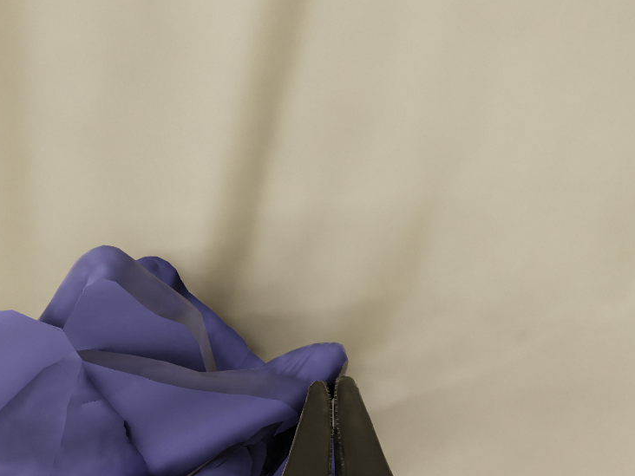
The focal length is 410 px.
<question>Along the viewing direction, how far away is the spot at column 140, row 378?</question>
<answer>9cm</answer>
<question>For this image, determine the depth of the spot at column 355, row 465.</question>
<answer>7cm</answer>
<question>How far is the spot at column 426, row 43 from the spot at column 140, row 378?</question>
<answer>14cm</answer>
